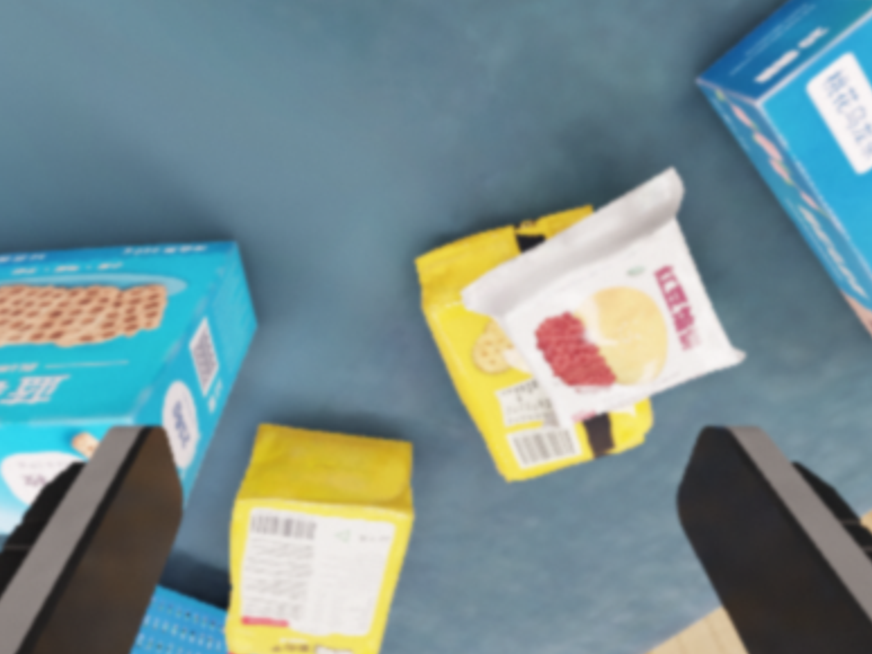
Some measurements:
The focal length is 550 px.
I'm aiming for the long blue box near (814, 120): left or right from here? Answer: Right.
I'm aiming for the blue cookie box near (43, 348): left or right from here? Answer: Left.
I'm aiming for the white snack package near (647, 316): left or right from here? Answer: Right.
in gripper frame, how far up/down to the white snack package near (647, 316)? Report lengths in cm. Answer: 5.2 centimeters down.
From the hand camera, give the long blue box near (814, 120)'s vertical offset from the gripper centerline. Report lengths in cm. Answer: 2.3 centimeters up.
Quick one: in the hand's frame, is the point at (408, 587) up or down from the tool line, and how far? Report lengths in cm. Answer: 35.9 centimeters down.
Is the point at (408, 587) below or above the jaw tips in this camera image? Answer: Below.
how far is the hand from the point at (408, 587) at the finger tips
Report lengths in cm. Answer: 41.2 centimeters.
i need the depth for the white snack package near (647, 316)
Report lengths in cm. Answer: 23.0 centimeters.
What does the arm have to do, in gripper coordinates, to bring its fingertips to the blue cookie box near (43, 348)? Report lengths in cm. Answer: 14.3 centimeters left / 5.5 centimeters down / 10.6 centimeters forward.
